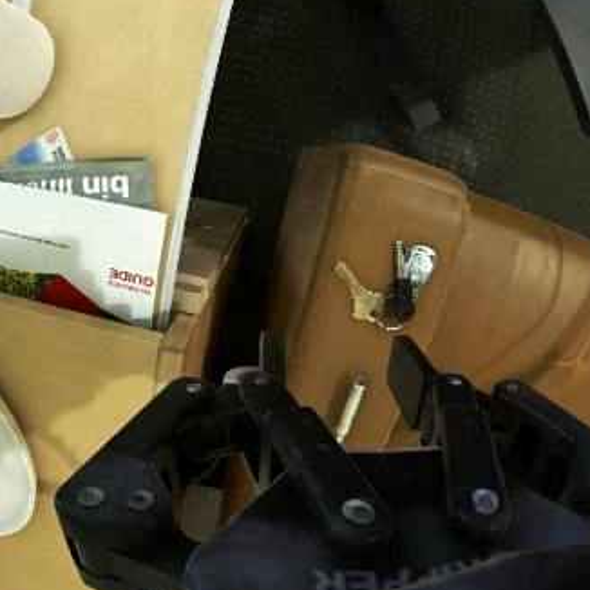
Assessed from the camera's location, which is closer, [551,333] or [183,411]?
[183,411]

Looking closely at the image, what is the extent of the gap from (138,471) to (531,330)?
644 mm

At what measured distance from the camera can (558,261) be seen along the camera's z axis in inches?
22.24

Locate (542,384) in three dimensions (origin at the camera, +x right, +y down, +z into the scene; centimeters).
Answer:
(40.8, 14.4, 62.2)

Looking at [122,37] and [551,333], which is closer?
[122,37]

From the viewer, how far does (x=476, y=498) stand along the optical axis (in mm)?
70

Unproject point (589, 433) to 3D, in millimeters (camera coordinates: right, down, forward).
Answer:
(81, 37, 95)

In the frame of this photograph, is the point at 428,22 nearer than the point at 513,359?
No

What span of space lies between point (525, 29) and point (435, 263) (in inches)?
38.05

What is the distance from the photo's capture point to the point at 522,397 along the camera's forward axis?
11.4 cm

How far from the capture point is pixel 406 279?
307mm

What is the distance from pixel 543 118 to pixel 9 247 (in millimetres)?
1169

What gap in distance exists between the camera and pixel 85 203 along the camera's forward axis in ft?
0.92

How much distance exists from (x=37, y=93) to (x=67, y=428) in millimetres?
263

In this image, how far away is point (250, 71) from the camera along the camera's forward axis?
2.847 feet

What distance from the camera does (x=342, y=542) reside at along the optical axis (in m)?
0.06

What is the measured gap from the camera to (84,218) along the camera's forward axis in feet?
0.93
